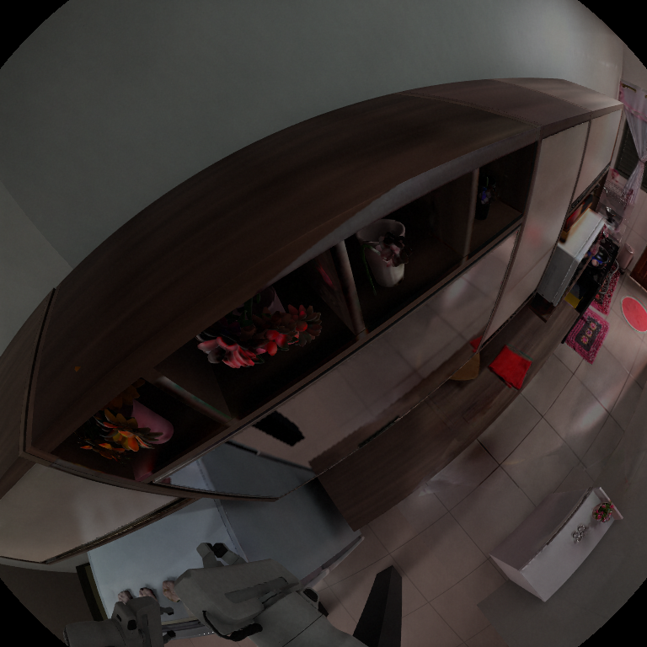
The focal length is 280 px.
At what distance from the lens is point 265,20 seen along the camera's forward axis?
268 mm

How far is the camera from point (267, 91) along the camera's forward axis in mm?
370

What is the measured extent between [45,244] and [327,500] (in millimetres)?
1890

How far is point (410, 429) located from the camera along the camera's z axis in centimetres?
135.7

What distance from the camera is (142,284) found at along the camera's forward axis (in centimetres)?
24.5

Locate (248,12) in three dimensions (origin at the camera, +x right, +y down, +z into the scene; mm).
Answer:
(-121, -501, 244)

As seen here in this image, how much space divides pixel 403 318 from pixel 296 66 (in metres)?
0.476

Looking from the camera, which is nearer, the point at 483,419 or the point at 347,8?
the point at 347,8

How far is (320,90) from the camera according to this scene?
410 mm

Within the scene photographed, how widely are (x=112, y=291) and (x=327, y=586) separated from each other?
96.93 inches

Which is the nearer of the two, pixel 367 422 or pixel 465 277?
pixel 465 277

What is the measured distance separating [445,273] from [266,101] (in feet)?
1.372

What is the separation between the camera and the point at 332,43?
13.54 inches

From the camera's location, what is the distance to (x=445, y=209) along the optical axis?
0.354 meters

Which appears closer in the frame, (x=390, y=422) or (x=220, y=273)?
(x=220, y=273)

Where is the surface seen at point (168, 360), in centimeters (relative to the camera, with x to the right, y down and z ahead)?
(-15.6, 3.8, 25.3)

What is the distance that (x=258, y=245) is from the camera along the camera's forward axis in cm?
22.3
